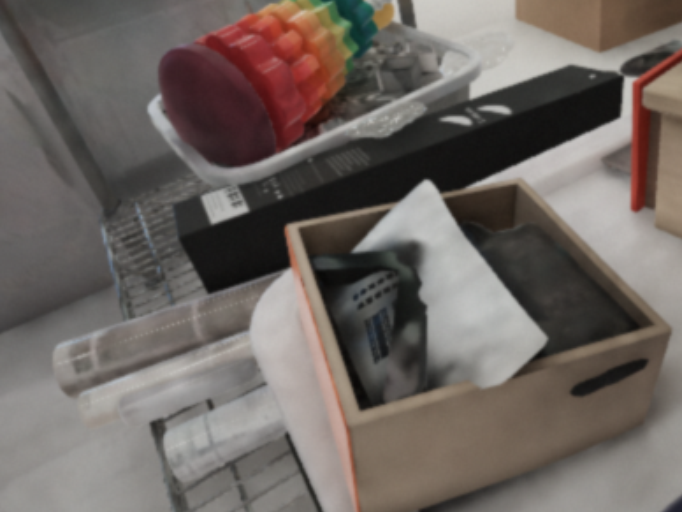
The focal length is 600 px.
> Need the farther of the leaflet at pixel [480, 347] and the stacking toy at pixel [225, 104] from the camera.
A) the stacking toy
B) the leaflet
A) the stacking toy
> How far away from the viewer does the greyish roll at pixel [222, 373] sit?
A) 287 mm
B) 1015 mm
C) 539 mm
C) 539 mm
> Camera-to-pixel [341, 169] range?
A) 584 mm
B) 831 mm
C) 411 mm
A) 584 mm
> What depth does the camera see the small wooden tray at pixel [399, 437] at?
A) 315 mm
B) 216 mm
C) 148 mm
D) 459 mm
B) 216 mm
